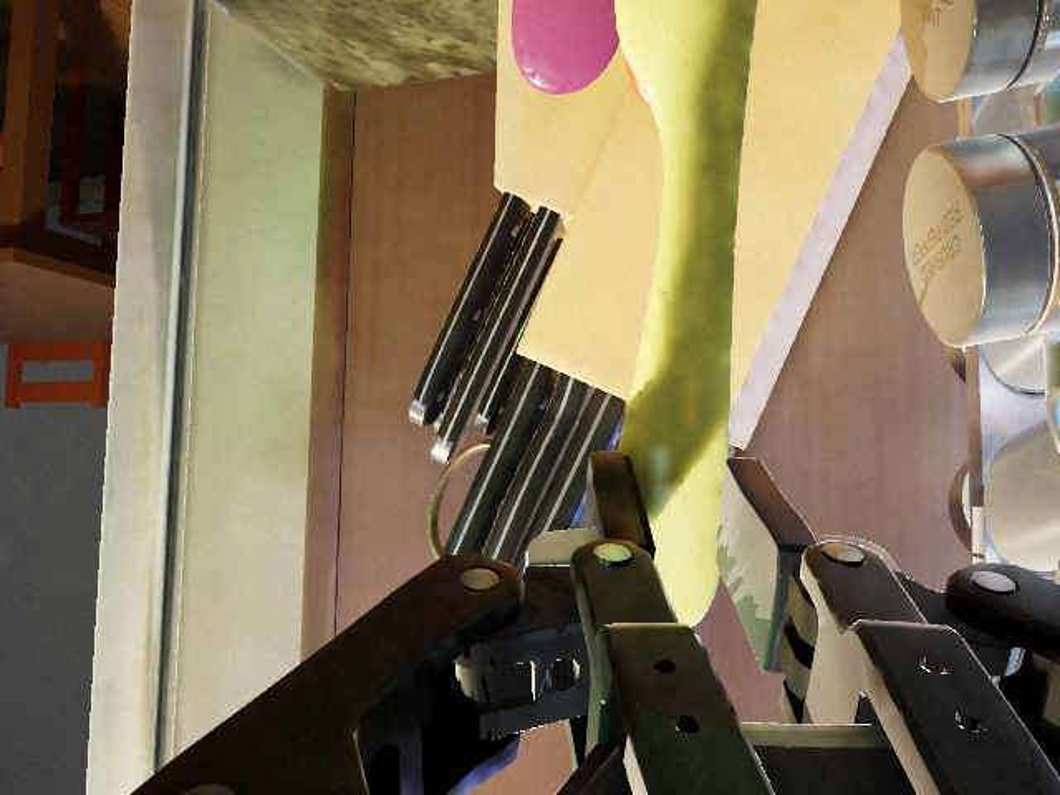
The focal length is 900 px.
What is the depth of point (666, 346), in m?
0.16
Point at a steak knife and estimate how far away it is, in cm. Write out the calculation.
Pixel: (434, 386)
Edge pixels: (418, 423), (517, 195)
Size in pixels = √((517 − 418)² + (423 − 195)²) = 249 px
Actual size ≈ 10.4 cm
Depth = focal length × actual size ÷ size in pixels = 900 × 10.4 ÷ 249 = 37.6 cm
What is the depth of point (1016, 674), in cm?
12.8
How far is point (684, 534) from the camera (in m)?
0.17
